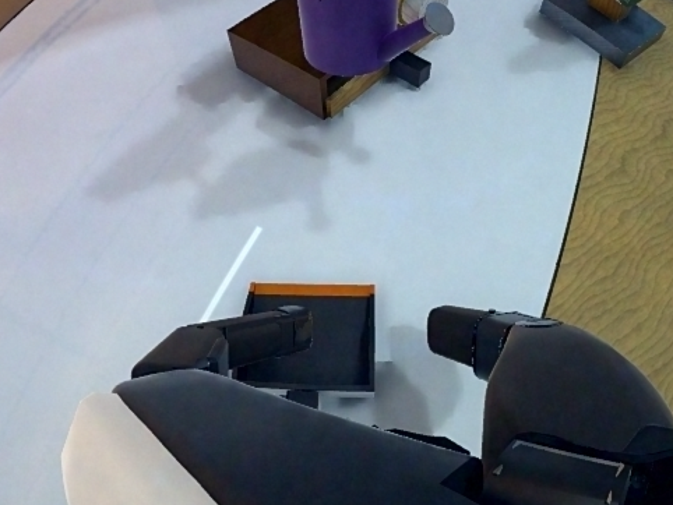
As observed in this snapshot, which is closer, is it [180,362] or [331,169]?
[180,362]

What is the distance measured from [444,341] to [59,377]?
0.20 m

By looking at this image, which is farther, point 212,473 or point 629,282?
point 629,282

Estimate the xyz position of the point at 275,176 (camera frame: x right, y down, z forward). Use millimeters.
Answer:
(-35, -44, 256)

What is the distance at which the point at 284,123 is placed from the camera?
27.4cm

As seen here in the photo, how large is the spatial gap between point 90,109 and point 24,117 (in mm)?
74

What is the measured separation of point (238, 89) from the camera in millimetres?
290

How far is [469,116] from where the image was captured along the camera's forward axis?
0.884 feet

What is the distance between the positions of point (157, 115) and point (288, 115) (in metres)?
0.10

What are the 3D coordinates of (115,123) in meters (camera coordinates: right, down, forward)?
(-0.159, -0.092, 0.287)

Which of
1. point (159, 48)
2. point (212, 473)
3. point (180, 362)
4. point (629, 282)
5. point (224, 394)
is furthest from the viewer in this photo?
point (159, 48)

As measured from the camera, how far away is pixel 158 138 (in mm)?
276

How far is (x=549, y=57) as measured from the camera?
0.968 feet

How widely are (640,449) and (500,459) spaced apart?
0.074ft

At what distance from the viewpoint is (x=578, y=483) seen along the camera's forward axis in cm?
4.2

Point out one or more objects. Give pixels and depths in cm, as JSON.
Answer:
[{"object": "stand", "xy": [601, 25], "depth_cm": 29.0}]

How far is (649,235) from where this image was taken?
226 millimetres

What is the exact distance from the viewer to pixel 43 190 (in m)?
0.27
